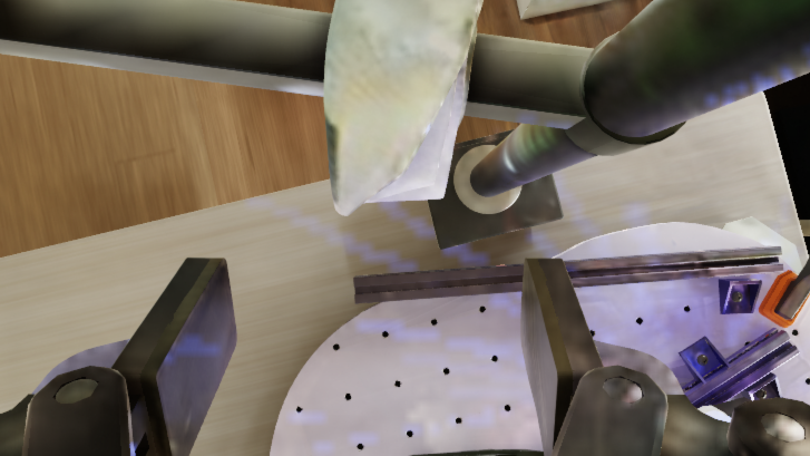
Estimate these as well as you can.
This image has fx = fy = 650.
Is the cloth at (410, 28) positioned less than 3.3 centimeters from the arm's fingertips?
Options: Yes | No
Answer: No
What move in the gripper's own frame would carry the fingertips to the spot at (691, 294)?
Options: left: 22.0 centimeters / down: 20.5 centimeters / forward: 32.2 centimeters | left: 22.0 centimeters / up: 20.5 centimeters / forward: 32.2 centimeters | right: 22.0 centimeters / up: 20.5 centimeters / forward: 32.2 centimeters | right: 22.0 centimeters / down: 20.5 centimeters / forward: 32.2 centimeters
Answer: right: 22.0 centimeters / down: 20.5 centimeters / forward: 32.2 centimeters
pointing at the spot at (227, 396): required horizontal and vertical move
Options: left: 14.8 centimeters / up: 27.8 centimeters | right: 14.8 centimeters / up: 27.8 centimeters | left: 14.8 centimeters / down: 27.8 centimeters | right: 14.8 centimeters / down: 27.8 centimeters
Answer: left: 14.8 centimeters / down: 27.8 centimeters
Quick check: fingertips to the spot at (438, 225), along the approach axis, how far?
Options: 33.1 centimeters | 10.9 centimeters | 15.8 centimeters | 22.9 centimeters
Answer: 33.1 centimeters
Which side of the fingers is the spot at (438, 225) on, and how far over?
Answer: right: 1.9 centimeters
